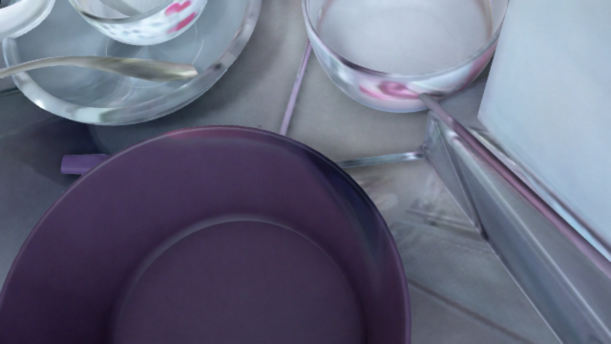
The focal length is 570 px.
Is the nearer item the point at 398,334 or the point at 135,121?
the point at 398,334

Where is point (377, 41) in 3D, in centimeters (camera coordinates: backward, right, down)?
(-43.2, 5.5, -9.9)

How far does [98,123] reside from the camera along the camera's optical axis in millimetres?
388

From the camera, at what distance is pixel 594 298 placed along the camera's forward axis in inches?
11.43

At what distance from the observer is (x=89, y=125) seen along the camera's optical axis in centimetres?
43.8

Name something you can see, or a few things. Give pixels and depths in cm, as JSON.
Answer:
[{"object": "spoon", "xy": [139, 67], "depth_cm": 40.8}]

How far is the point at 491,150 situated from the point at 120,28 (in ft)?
0.852

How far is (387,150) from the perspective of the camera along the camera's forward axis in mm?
400

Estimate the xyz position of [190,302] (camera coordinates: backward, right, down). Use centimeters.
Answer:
(-36.7, -7.4, 8.4)

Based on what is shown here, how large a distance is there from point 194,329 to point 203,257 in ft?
0.153

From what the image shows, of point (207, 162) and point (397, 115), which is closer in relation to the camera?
point (207, 162)

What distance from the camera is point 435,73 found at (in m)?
0.335

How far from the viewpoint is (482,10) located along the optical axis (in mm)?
403

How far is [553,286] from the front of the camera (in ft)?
1.014

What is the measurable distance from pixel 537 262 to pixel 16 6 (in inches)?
15.19

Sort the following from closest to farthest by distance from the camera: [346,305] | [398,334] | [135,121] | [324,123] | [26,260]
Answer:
[398,334] < [26,260] < [346,305] < [135,121] < [324,123]

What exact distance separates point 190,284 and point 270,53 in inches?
7.45

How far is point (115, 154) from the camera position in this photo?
0.316 m
